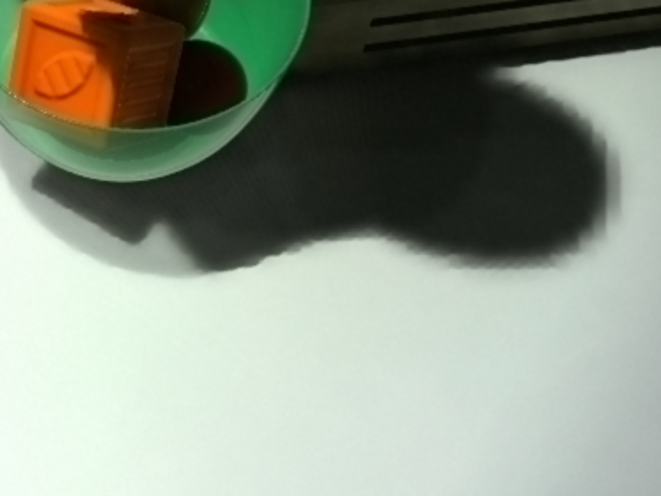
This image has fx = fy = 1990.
> I want to know how far the spot at (x=264, y=316) is from the camera. Answer in m.
approx. 0.832m
> How far is the spot at (x=321, y=479) from where the picture was taken? Answer in m.
approx. 0.796m
> What's the camera depth reading for the spot at (x=647, y=482)? Answer in m.
approx. 0.818m
> Please determine how far apart the spot at (x=264, y=316) and the spot at (x=647, y=482) are. Answer in m.
approx. 0.170m
> Tell me how far into the scene the spot at (x=280, y=337) sits, measured from the camera. Answer in m.
approx. 0.828m
